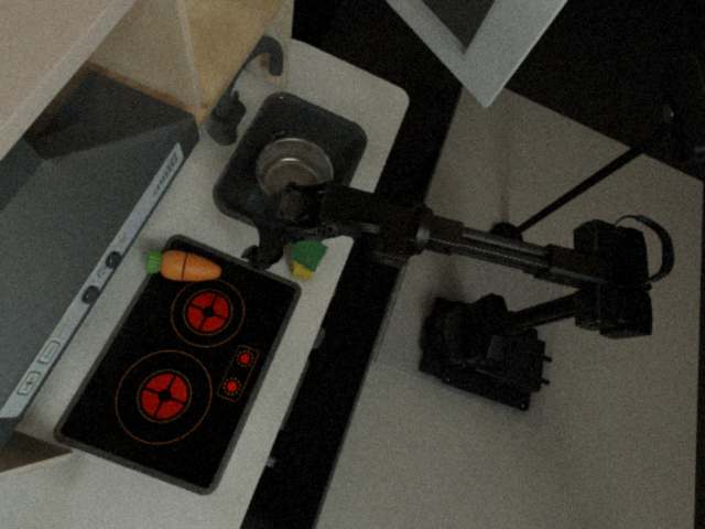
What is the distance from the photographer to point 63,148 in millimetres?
254

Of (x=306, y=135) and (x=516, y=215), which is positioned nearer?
(x=306, y=135)

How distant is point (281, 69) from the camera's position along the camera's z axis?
61.2 cm

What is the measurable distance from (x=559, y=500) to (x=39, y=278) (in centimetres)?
78.9

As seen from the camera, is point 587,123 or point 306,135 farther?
point 587,123

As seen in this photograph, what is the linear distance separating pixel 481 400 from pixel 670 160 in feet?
5.048

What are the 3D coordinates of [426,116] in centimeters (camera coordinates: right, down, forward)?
(26.0, -51.9, 145.0)

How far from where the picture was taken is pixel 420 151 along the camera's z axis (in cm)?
139.5

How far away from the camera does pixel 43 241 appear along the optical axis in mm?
243

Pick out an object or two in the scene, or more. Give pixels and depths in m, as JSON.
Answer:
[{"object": "orange carrot", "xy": [196, 266], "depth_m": 0.526}, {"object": "green block", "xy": [302, 249], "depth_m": 0.519}]

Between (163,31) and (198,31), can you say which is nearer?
(163,31)

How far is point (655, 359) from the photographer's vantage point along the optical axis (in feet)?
2.678

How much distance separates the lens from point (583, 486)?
2.310 ft

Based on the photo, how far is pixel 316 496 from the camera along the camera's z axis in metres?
1.001

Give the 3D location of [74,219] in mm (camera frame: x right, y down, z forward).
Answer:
(-171, -27, 255)

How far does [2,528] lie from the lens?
434mm

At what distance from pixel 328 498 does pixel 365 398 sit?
0.153 m

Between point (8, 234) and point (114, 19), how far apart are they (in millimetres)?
130
